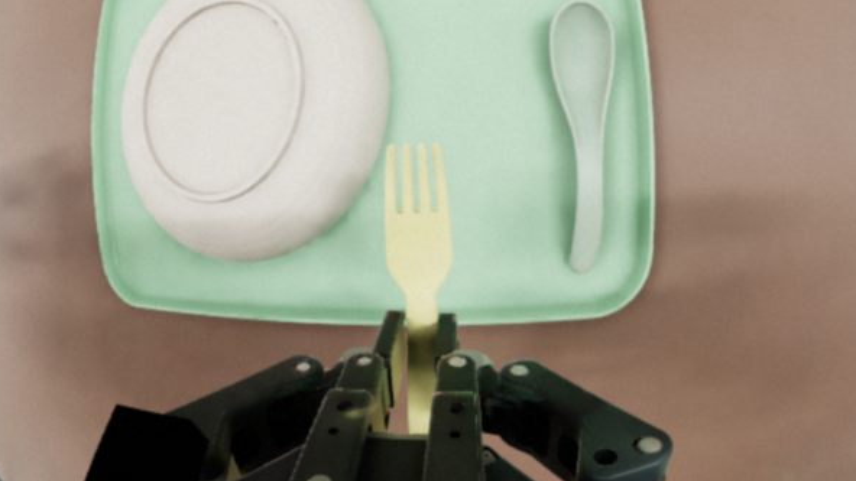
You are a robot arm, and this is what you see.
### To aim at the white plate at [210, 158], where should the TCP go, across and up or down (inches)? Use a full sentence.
The alignment correction needed for the white plate at [210, 158] in the gripper frame is 4.8 in left and 3.0 in up.

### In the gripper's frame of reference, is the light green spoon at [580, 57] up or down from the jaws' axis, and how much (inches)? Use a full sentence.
The up/down move of the end effector in its own frame that lines it up with the light green spoon at [580, 57] is 5.1 in up.

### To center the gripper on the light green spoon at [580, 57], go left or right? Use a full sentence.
With the gripper as reference, the light green spoon at [580, 57] sits to the right.

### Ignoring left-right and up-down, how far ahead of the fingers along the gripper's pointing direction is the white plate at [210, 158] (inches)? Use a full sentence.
The approach depth from the fingertips to the white plate at [210, 158] is about 1.8 in.

